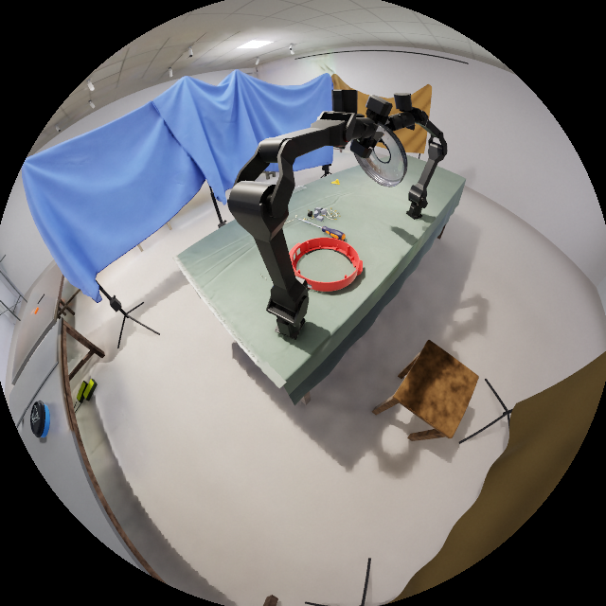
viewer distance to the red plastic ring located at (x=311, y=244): 77.1 cm
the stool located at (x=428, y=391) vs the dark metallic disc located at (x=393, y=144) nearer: the dark metallic disc
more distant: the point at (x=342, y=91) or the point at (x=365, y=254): the point at (x=365, y=254)
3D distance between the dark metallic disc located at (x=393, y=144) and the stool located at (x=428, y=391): 92.0 cm
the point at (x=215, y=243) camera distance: 85.5 cm
